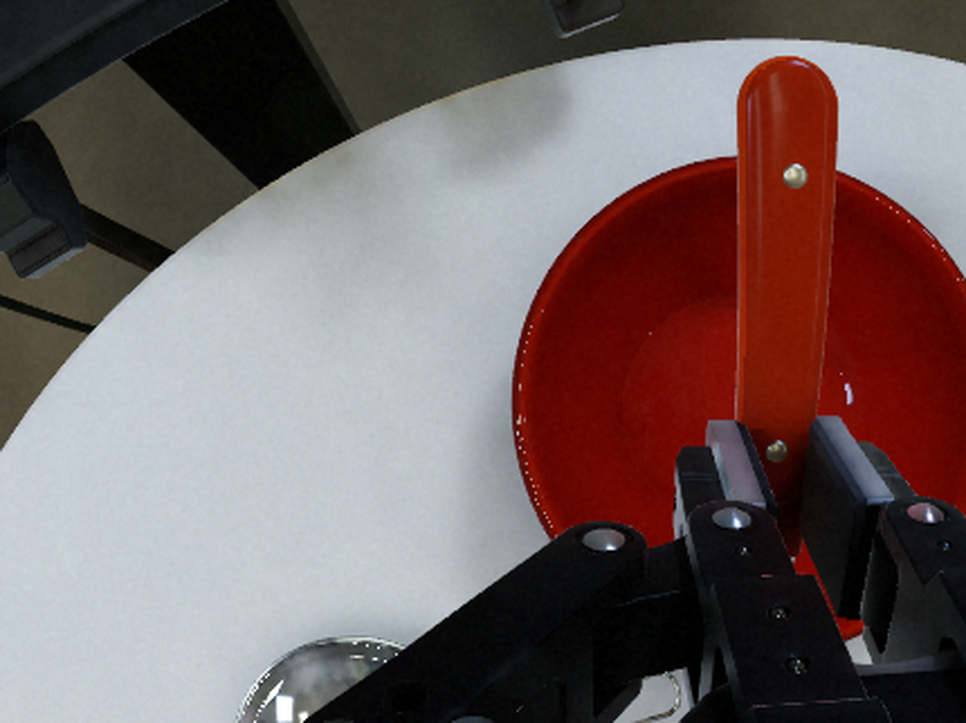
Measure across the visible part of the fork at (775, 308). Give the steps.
Actual span ≈ 1.5 cm
Opposite edges: (739, 308), (826, 308)
Span in pixels = 826 − 739 = 87 px
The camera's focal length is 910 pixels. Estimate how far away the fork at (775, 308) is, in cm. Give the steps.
Depth = focal length × actual span / span in pixels = 910 × 1.5 / 87 = 15.7 cm
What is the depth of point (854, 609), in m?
0.140
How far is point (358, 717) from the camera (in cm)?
8.6
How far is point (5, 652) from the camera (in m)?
0.318
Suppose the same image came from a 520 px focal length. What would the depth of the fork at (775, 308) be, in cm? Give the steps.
Depth = focal length × actual span / span in pixels = 520 × 1.5 / 87 = 9.0 cm
